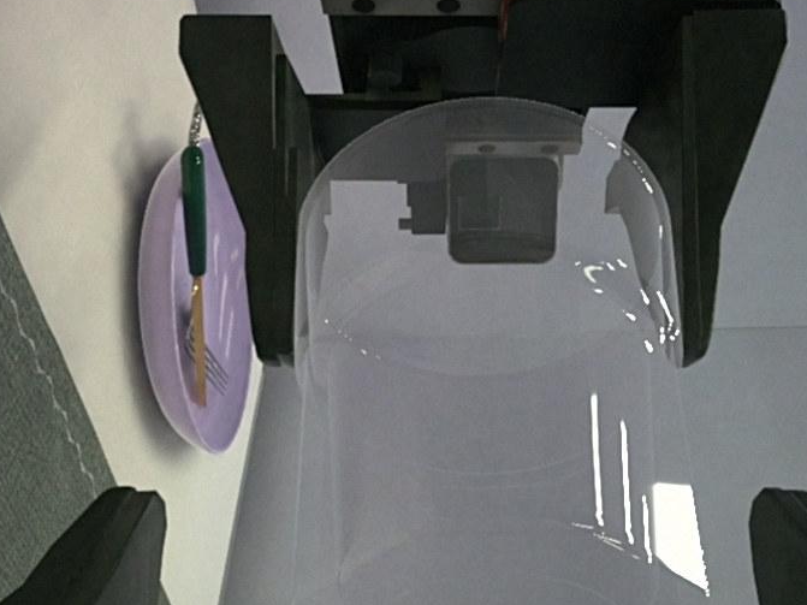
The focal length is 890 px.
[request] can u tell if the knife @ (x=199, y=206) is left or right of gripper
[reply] Left!
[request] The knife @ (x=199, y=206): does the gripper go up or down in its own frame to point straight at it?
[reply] In the gripper frame, the vertical direction toward the knife @ (x=199, y=206) is down.
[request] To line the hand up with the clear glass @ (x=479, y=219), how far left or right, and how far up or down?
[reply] 0.4 cm right and 5.3 cm up, then it's aligned.
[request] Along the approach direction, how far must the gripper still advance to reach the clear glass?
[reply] That'd be 3.1 cm.
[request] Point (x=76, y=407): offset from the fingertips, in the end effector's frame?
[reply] In the end effector's own frame, reaching point (x=76, y=407) takes a move of 16.1 cm left, 9.0 cm down and 25.2 cm forward.
